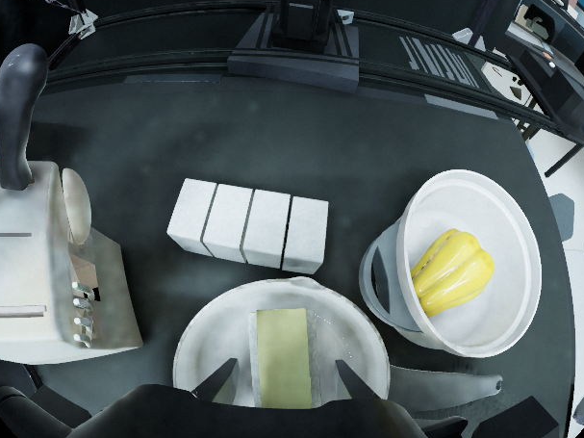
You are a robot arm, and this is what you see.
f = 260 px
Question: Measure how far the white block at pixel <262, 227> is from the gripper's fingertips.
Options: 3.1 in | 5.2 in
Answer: 3.1 in

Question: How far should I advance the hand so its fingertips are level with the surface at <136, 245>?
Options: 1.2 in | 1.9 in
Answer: 1.9 in

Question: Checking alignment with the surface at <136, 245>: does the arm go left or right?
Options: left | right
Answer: left

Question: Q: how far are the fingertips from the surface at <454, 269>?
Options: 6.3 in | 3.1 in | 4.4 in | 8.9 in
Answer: 4.4 in

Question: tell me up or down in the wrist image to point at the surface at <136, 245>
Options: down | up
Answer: up

